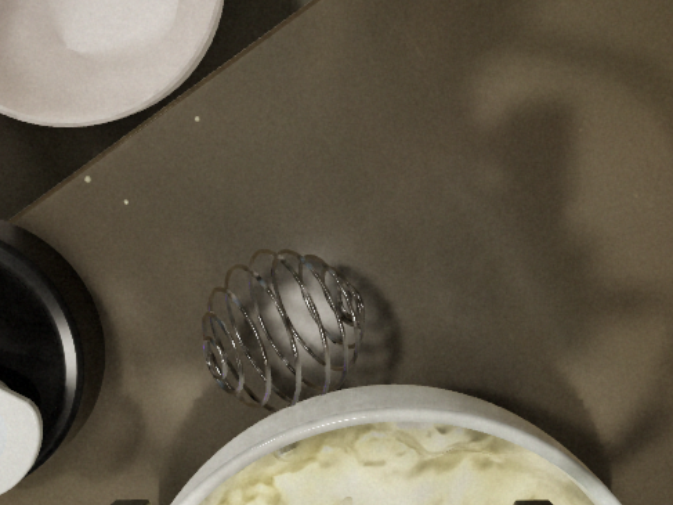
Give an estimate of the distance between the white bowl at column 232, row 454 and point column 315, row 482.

My estimate is 3.0 cm.

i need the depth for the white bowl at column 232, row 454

That's 21.0 cm.

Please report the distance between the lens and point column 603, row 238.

Around 26.8 cm.

